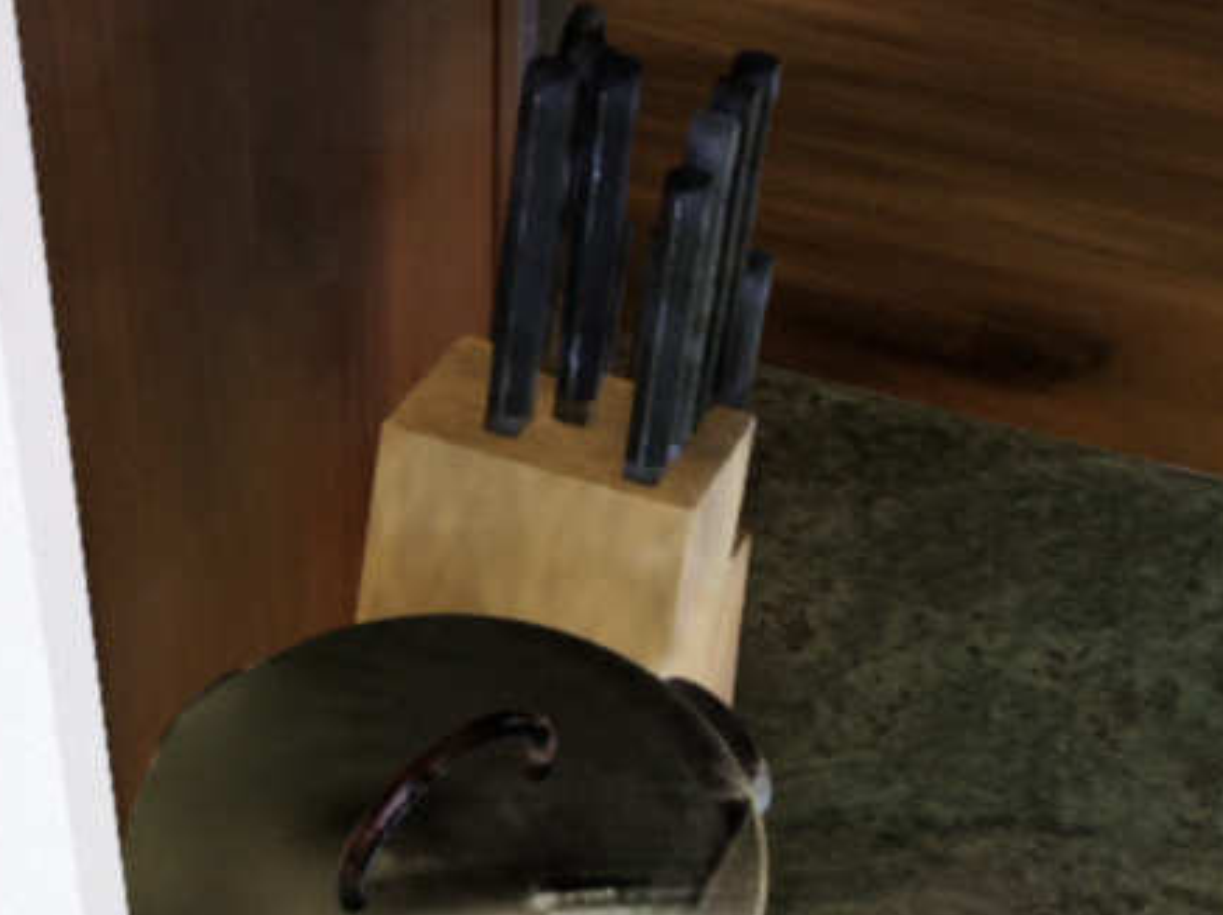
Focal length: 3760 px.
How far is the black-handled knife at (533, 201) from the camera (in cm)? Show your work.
True size ≈ 12.7 cm
Edge pixels: (503, 436), (553, 56)
Size in the image = sqrt((553 - 503)^2 + (436 - 56)^2) = 383 px
Depth = focal length * true size / size in the image = 3760 * 12.7 / 383 = 124.7 cm
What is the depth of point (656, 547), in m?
1.196
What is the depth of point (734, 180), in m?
1.191
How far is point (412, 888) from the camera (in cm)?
94.3
